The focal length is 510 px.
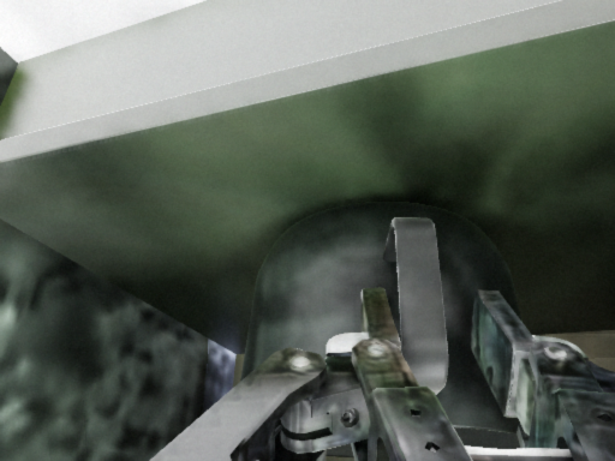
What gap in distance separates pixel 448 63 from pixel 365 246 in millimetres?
72

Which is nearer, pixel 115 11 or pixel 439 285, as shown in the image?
pixel 439 285

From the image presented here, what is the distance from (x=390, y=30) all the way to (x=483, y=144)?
0.05 meters

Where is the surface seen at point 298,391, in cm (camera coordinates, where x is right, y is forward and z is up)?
(-0.2, 10.8, -3.4)

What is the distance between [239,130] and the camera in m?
0.17

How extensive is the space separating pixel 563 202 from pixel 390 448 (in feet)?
0.52

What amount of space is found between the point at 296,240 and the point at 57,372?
14.5 centimetres

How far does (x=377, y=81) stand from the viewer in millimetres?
151

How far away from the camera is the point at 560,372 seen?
0.11 metres

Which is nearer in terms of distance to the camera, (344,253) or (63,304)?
(344,253)

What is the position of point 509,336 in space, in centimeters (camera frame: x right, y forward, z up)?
(5.2, 13.2, -2.8)

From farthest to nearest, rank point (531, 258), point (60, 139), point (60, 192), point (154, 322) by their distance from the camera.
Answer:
1. point (154, 322)
2. point (531, 258)
3. point (60, 192)
4. point (60, 139)

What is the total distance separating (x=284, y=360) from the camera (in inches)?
4.60

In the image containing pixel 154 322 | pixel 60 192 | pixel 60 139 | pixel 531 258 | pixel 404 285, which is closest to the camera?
pixel 404 285

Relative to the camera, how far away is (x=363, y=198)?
209 millimetres

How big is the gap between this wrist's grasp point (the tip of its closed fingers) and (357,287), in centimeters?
2.7

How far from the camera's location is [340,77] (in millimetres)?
154

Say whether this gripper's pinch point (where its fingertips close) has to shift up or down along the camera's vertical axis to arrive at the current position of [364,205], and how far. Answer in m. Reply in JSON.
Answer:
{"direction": "up", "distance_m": 0.038}

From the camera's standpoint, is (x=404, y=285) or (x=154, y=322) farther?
(x=154, y=322)

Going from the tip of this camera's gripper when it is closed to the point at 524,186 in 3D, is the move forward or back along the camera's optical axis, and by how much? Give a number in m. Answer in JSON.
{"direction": "forward", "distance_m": 0.030}

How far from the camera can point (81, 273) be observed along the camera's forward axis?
0.909ft

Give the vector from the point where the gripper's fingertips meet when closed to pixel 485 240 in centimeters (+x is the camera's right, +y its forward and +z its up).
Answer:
(3.4, 4.1, 2.4)

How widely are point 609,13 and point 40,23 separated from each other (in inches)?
9.06

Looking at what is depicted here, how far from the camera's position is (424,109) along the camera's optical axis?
0.16 meters

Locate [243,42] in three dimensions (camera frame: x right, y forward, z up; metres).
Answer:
(-0.025, 0.197, 0.073)

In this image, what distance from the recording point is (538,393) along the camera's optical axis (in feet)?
0.37
